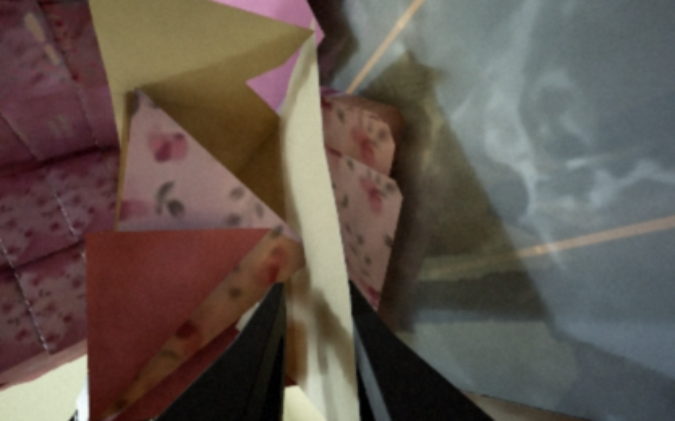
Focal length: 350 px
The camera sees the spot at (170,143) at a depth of 4.7 in.
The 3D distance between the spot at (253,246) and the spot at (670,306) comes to 4.3 in.
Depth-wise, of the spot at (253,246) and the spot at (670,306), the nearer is the spot at (670,306).
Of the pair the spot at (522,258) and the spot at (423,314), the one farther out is the spot at (423,314).
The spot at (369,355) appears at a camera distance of 2.7 in.
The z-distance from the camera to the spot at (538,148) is 3.5 in.
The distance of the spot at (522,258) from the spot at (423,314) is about 2.4 in.
